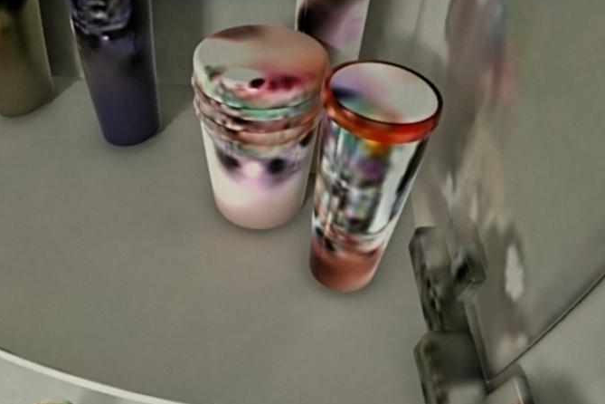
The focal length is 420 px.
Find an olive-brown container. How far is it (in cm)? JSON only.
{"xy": [7, 36], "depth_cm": 23.6}
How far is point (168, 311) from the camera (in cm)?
18.7
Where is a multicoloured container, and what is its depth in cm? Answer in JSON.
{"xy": [385, 128], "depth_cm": 13.4}
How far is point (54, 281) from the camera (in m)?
0.185
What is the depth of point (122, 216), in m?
0.227
